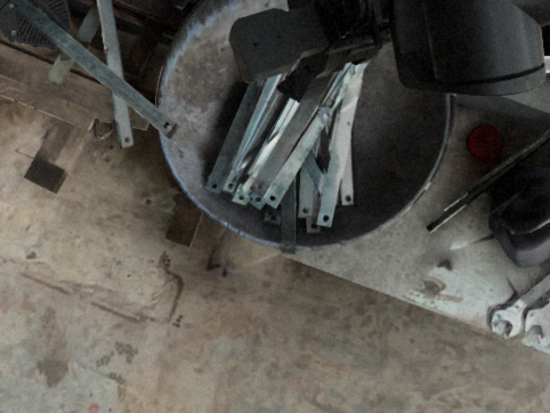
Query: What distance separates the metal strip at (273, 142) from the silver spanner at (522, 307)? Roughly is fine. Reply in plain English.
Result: Straight-line distance, the metal strip at (273, 142) to the silver spanner at (522, 307): 14 in.
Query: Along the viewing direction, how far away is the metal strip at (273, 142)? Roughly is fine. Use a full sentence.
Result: Relative to the camera, the metal strip at (273, 142) sits at a depth of 36 in.
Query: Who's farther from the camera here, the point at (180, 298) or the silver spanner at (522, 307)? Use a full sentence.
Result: Ranking the point at (180, 298) and the silver spanner at (522, 307) by depth, the farther comes out as the point at (180, 298).
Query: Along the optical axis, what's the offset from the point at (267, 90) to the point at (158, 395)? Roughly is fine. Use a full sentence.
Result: Behind the point at (267, 90), at a greater camera distance, sits the point at (158, 395), by 27 in.
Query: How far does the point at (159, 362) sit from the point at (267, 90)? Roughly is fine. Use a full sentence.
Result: The vector from the point at (267, 90) to the point at (159, 362) has a length of 34 in.
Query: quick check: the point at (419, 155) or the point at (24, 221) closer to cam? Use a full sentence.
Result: Looking at the point at (419, 155) and the point at (24, 221), what sits nearer the lens is the point at (419, 155).
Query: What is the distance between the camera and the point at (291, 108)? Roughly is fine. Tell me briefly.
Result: The depth of the point at (291, 108) is 36 in.
